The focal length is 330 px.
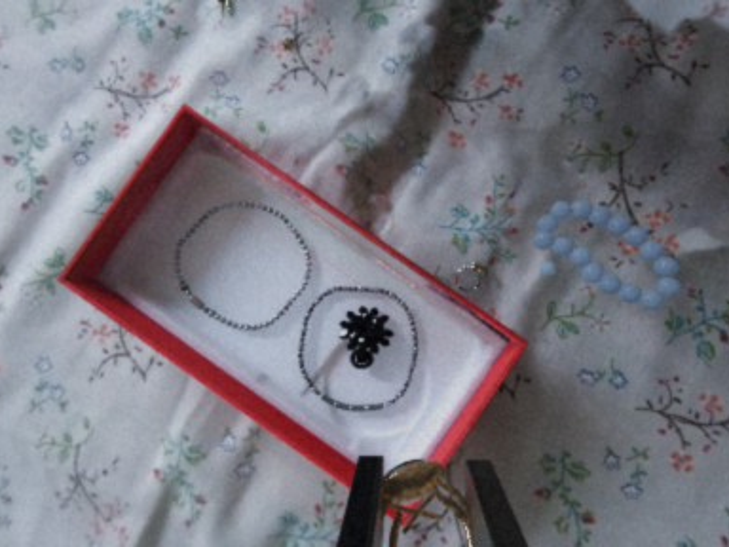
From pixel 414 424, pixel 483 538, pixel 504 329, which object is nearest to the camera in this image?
pixel 483 538

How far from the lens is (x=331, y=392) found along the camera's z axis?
0.165 m

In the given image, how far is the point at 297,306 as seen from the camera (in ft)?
0.551

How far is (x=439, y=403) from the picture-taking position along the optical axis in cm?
15.8

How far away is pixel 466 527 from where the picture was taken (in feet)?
0.263

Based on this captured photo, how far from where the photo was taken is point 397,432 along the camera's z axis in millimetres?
161

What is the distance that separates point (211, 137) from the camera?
0.542ft

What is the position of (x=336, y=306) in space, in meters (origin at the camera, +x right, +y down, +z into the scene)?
(-0.013, 0.016, 0.165)

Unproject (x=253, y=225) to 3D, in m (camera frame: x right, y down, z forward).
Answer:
(-0.054, -0.024, 0.171)

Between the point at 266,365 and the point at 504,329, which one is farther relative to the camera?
the point at 266,365

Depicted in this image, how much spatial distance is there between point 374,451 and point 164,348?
10.4cm

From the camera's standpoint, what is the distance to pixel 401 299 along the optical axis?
0.529ft

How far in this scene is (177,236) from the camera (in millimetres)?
176

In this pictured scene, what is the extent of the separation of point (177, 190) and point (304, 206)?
0.062 m

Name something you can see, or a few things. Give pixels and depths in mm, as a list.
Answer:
- red open gift box (247, 261): 171 mm
- gold ring (414, 473): 83 mm
- light blue bead bracelet (612, 283): 163 mm
- black flower ring (369, 333): 152 mm

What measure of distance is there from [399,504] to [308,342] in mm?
94

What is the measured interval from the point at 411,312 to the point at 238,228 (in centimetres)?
9.4

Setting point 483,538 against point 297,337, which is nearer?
point 483,538
